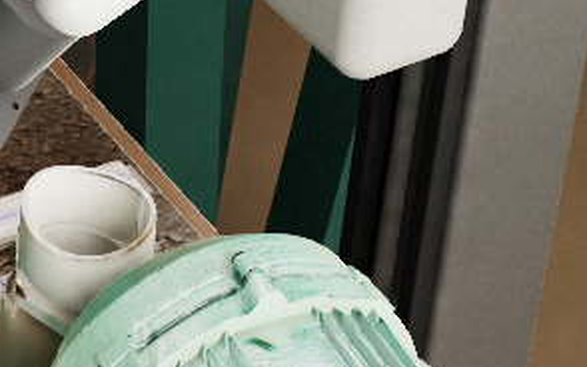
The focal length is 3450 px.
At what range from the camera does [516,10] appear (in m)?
2.20

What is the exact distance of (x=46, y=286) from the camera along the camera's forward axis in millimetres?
1757

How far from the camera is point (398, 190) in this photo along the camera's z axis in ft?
7.59

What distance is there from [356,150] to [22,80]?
87.4 centimetres

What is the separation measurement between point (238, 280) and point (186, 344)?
4.3 cm

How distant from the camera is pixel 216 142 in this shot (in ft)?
9.49

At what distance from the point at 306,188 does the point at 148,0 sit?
0.40 meters

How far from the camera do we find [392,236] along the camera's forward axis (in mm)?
2340

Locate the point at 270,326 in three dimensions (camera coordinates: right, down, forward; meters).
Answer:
(-0.011, 0.069, 1.670)

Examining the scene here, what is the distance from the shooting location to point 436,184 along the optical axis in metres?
2.27

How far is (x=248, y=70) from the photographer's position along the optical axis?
3.65 m

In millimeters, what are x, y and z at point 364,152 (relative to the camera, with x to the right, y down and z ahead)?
(48, -21, 2327)

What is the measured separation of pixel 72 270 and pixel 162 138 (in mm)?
1108

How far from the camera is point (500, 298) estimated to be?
2.38m

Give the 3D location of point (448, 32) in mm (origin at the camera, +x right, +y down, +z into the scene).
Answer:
(95, -92, 2116)

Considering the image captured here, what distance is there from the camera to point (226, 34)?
322.0 centimetres
